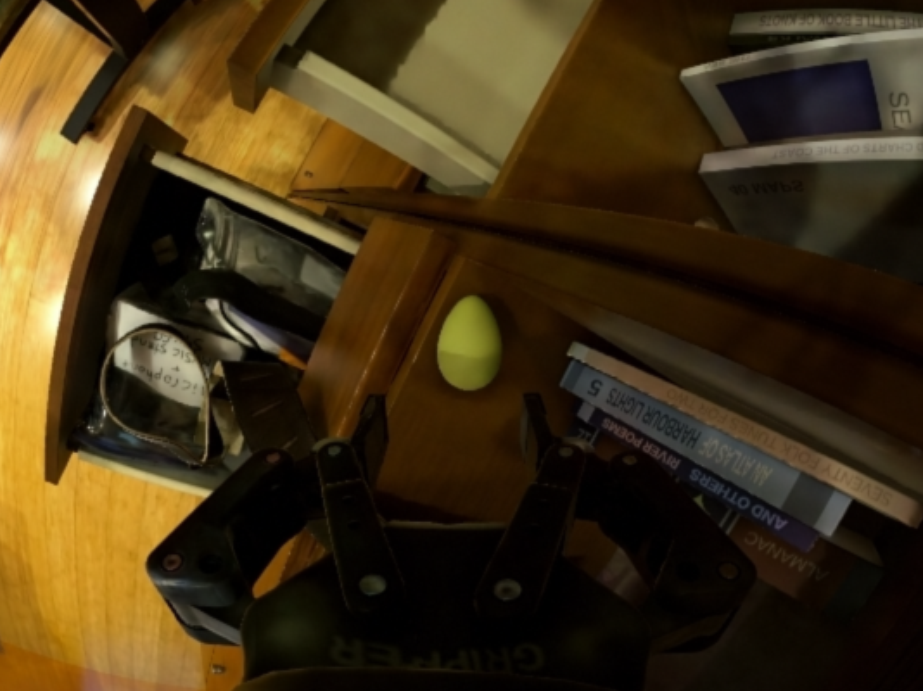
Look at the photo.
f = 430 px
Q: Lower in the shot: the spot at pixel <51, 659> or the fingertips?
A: the spot at pixel <51, 659>
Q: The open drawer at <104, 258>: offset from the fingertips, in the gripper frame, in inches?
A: left by 12.1 in, then up by 2.3 in, then forward by 5.1 in
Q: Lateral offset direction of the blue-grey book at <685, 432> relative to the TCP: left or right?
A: right
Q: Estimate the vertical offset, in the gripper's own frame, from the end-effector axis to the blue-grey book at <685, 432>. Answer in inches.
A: down by 1.6 in
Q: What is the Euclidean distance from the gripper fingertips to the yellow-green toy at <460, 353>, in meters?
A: approx. 0.060 m
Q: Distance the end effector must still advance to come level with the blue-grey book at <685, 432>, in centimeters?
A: approx. 4.1 cm
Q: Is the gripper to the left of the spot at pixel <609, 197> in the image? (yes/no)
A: yes
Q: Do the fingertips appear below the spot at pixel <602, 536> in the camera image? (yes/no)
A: no
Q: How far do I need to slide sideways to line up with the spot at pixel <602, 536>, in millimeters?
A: right by 162 mm
